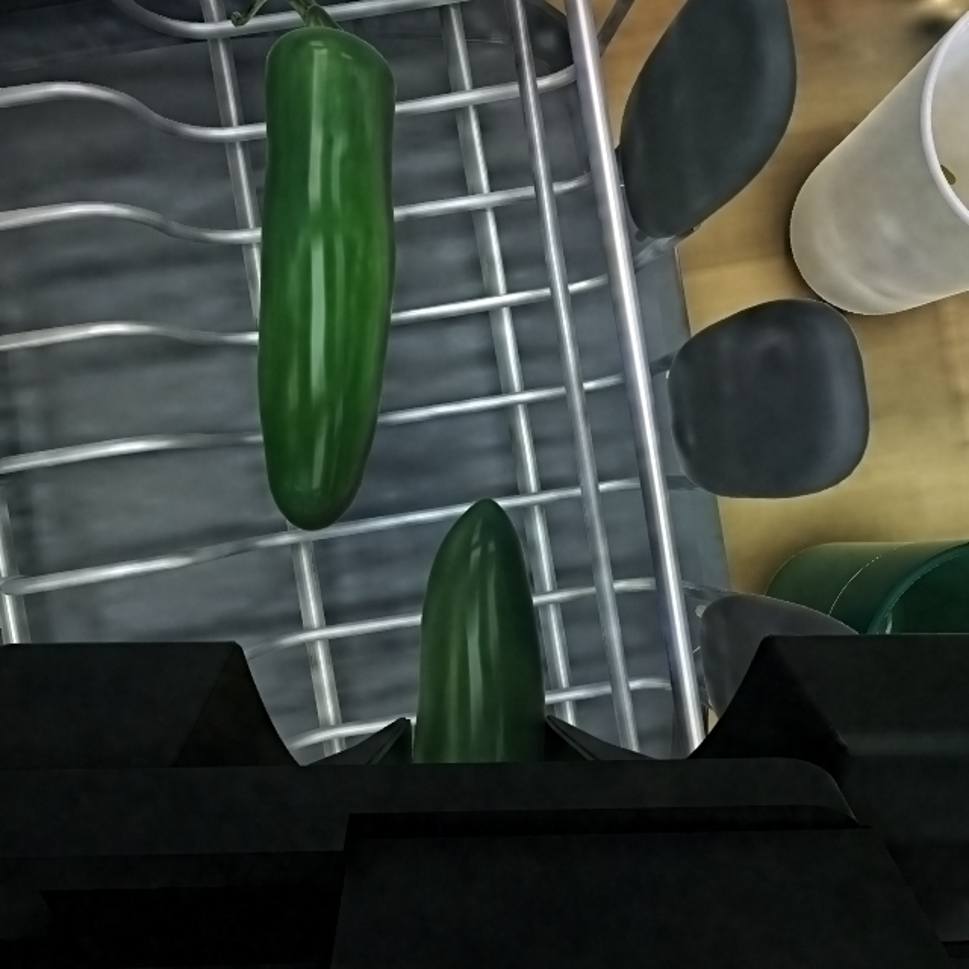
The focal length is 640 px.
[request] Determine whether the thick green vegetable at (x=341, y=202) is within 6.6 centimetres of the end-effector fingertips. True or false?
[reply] false
